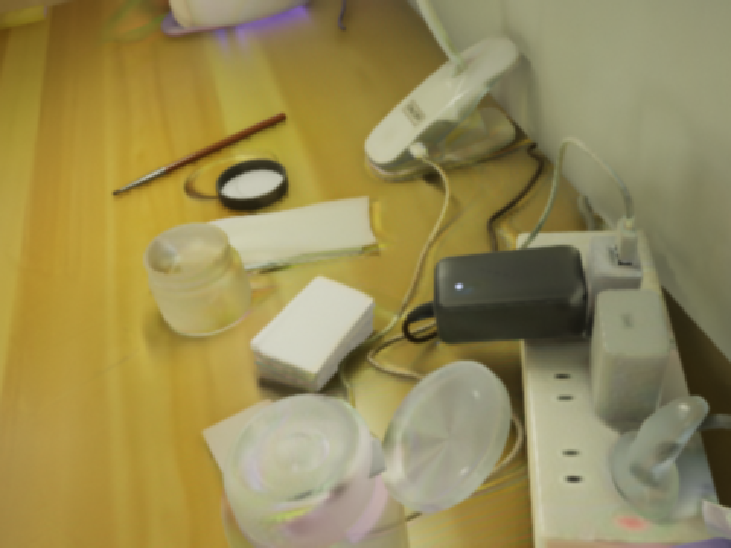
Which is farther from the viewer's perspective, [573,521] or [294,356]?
[294,356]

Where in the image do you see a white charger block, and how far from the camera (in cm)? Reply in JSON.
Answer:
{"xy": [620, 395], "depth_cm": 31.7}

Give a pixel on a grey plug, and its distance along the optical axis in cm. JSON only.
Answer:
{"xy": [644, 495], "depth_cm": 29.5}

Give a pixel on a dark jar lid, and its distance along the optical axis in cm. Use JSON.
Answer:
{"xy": [255, 191], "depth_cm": 54.4}

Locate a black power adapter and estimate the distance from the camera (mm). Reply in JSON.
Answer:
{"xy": [486, 312], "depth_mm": 351}

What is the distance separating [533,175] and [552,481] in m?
0.257

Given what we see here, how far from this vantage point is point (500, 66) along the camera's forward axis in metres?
0.509

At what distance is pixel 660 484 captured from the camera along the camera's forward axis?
29.4 centimetres

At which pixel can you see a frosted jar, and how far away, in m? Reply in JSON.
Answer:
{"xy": [201, 294], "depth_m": 0.420}

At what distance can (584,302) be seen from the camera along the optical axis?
1.119ft

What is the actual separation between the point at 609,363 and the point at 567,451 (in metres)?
0.044

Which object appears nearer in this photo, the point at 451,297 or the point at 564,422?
the point at 564,422

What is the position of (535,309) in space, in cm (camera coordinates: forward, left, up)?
(34.6, -7.7, -1.6)

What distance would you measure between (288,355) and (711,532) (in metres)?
0.210

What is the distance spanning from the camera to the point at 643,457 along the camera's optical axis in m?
0.295

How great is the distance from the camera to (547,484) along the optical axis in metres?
0.311

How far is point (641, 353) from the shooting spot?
300 millimetres

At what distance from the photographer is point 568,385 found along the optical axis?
347 mm

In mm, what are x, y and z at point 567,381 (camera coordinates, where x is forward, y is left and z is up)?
(349, -92, -49)

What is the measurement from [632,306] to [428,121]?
240 mm

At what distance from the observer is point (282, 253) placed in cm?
47.7

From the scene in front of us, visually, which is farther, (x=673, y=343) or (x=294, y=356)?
(x=294, y=356)
